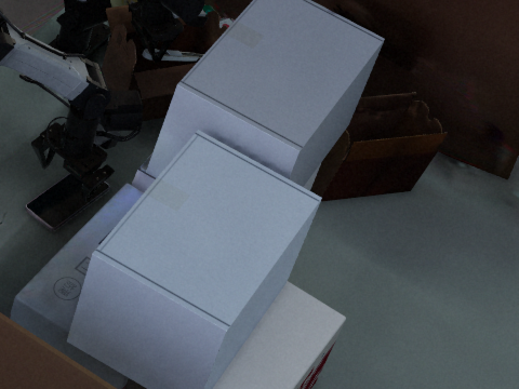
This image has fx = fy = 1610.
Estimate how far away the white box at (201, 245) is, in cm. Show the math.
True size ~ 39.8 cm
Edge pixels: (126, 375), (252, 160)
Size in pixels = sqrt((252 - 126)**2 + (375 - 160)**2) = 249 px
Distance from the camera = focal length * true size / size in pixels = 1610 * 39.8 / 249 = 257.3 cm
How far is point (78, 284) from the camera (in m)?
2.608
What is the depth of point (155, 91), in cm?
304.8
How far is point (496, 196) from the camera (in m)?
3.250
